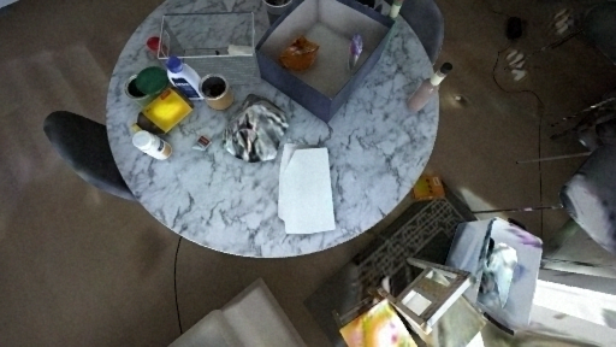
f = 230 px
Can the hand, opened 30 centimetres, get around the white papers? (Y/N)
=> Y
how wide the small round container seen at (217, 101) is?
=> 8.0 centimetres
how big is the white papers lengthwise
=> 25.4 centimetres
